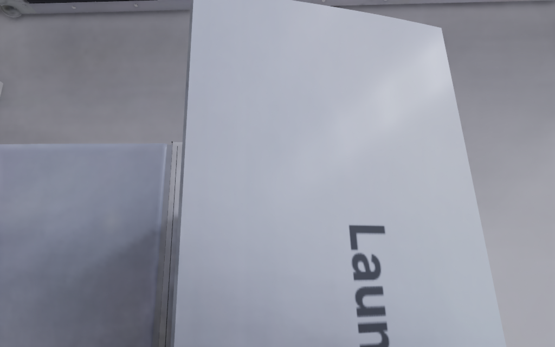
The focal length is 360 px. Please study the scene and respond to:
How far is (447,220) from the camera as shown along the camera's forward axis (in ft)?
0.338

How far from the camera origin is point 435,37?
0.125 m

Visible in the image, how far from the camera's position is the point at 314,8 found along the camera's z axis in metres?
0.115

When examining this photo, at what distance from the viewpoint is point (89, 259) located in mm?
192

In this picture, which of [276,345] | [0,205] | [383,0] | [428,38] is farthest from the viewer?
[383,0]

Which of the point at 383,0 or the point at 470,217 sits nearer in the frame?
the point at 470,217

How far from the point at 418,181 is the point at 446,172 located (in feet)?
0.037

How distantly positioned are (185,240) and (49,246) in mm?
147

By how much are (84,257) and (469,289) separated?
180mm

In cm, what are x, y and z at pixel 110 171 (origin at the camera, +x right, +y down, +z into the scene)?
(-9.5, -0.1, 20.8)

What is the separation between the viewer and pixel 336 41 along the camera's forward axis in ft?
0.370

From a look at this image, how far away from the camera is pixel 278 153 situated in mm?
97

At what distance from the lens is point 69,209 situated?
199mm

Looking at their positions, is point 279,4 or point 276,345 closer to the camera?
point 276,345

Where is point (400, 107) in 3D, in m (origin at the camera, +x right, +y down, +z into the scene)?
(0.038, -0.020, 0.111)

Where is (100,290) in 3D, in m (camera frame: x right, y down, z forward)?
(-0.091, 0.060, 0.188)

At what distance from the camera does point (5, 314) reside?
181mm

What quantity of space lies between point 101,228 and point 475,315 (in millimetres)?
179

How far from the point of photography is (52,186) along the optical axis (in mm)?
203

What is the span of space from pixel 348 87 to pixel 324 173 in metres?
0.029

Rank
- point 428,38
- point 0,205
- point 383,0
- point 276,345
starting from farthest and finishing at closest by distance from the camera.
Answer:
point 383,0
point 0,205
point 428,38
point 276,345

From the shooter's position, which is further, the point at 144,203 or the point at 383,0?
the point at 383,0
